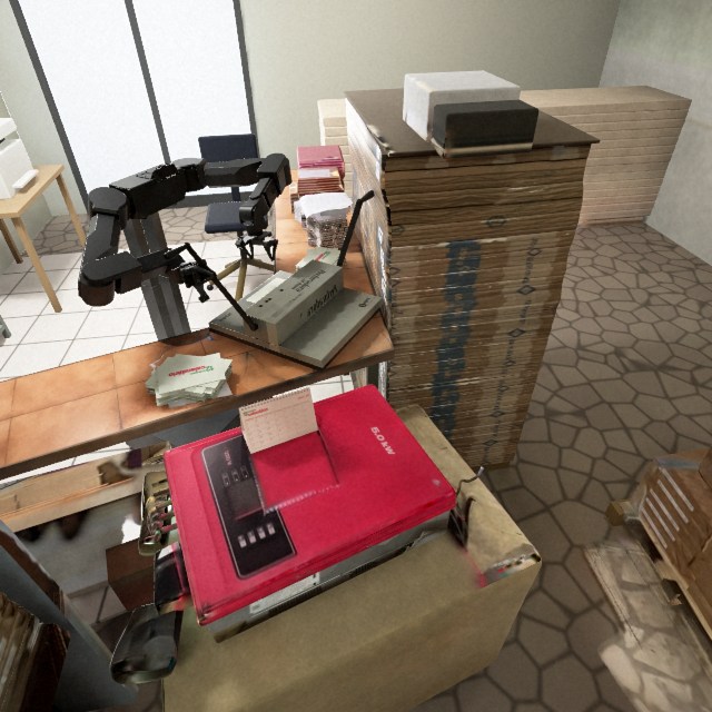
> Taking depth into account, what's the distance between the pink-red paper packages at x=332, y=158 and the white desk calendar at x=258, y=421? Round it.
1.9 meters
> Which one is deeper in the image, the spot at x=527, y=225 or the white desk calendar at x=258, y=421?
the spot at x=527, y=225
> How far do you reckon the thin calendar slab at x=205, y=371 is from the spot at x=224, y=165? Round it.
0.9 meters
> Out of the thin calendar slab at x=205, y=371 and the pink-red paper packages at x=332, y=158, which one is the farther away?
the pink-red paper packages
> Compared with the spot at x=106, y=423, is the spot at x=389, y=389 closer to the camera? True or false?
false
